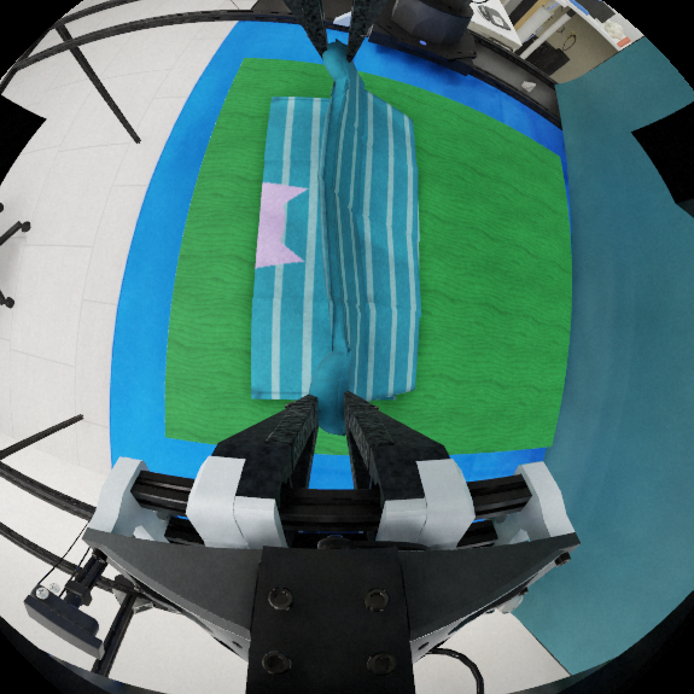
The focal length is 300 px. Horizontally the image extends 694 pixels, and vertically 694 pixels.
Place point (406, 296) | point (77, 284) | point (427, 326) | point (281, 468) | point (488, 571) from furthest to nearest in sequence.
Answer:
point (77, 284) → point (427, 326) → point (406, 296) → point (281, 468) → point (488, 571)

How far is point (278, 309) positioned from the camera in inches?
9.50

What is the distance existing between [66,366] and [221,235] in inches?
49.27

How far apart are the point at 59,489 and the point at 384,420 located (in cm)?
134.0

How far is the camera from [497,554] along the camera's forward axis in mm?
54

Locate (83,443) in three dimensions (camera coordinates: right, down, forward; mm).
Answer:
(-1131, 407, 906)

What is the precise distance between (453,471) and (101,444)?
1.40 metres

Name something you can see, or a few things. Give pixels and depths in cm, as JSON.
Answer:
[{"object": "green board", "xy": [508, 316], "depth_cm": 30.2}]

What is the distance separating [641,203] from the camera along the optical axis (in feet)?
0.96

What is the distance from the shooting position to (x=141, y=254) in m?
0.31

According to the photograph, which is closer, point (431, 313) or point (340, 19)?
point (431, 313)

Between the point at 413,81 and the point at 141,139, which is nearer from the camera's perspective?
the point at 413,81

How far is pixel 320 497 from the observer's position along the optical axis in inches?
3.16

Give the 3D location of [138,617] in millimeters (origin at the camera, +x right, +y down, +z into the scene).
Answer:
(-494, 637, 383)

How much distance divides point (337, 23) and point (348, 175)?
454 millimetres

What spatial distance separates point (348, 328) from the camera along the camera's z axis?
0.18 meters

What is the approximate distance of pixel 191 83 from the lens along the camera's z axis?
2.985 ft

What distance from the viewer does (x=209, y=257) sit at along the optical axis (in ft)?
0.78
